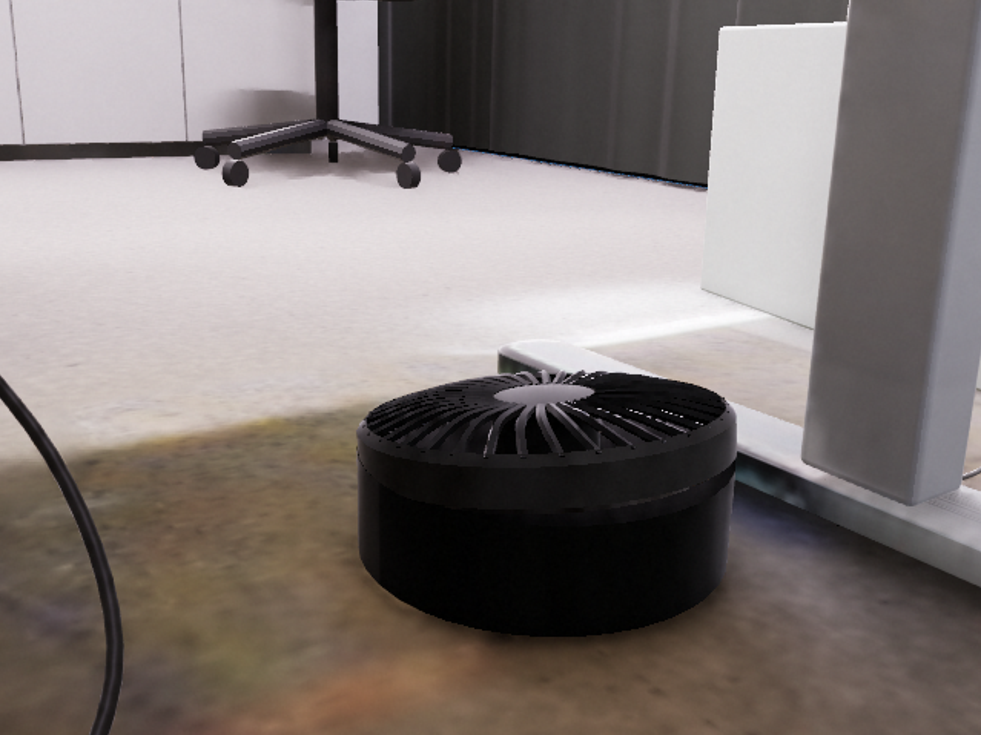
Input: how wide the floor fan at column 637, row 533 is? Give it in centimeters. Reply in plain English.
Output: Around 19.2 cm across.
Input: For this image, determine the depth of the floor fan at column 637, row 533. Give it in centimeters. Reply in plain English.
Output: It's 47.5 cm away.
